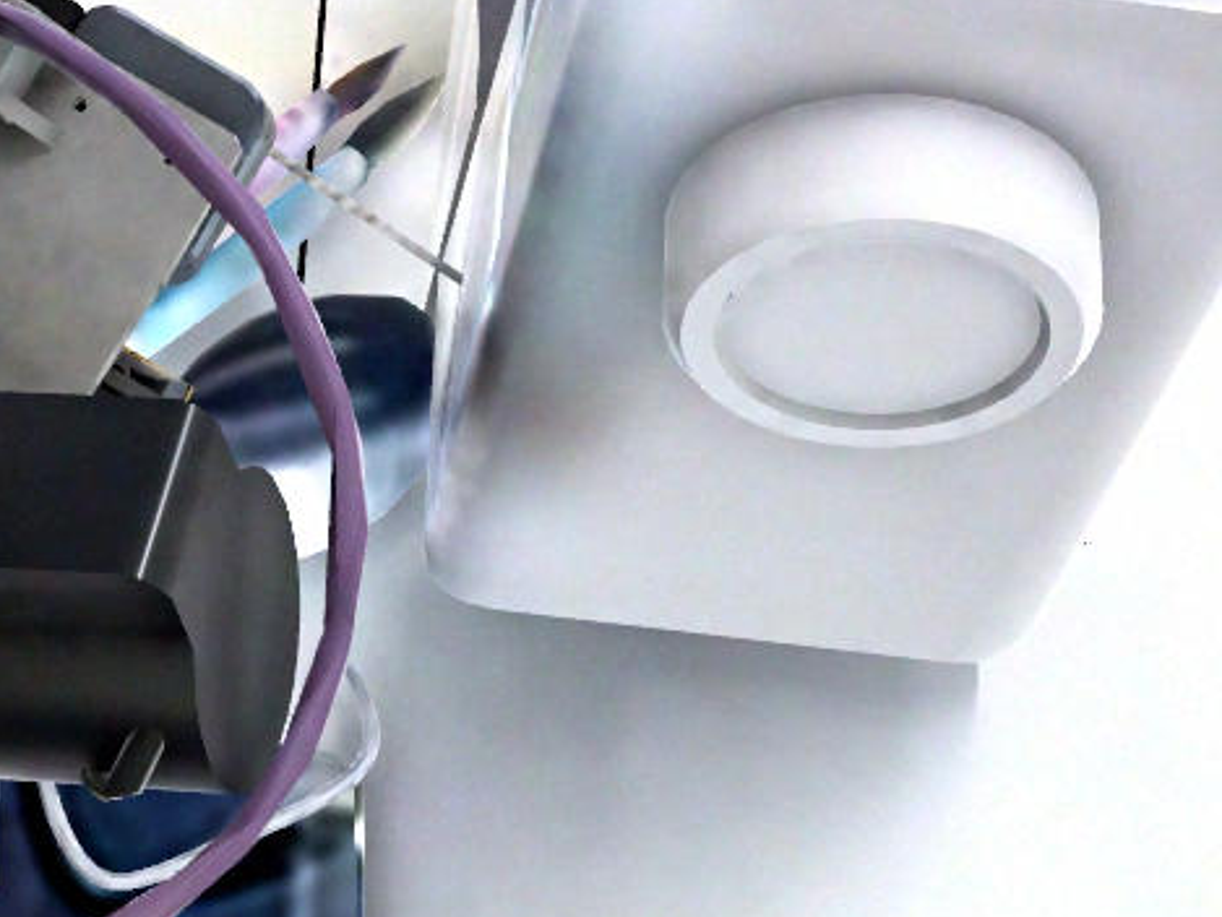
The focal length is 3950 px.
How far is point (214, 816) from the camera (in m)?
0.805
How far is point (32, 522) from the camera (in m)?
0.646
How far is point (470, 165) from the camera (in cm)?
82.2
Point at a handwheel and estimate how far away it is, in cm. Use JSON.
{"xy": [895, 293], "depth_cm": 68.7}
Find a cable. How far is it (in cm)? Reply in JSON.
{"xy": [353, 683], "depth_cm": 82.8}
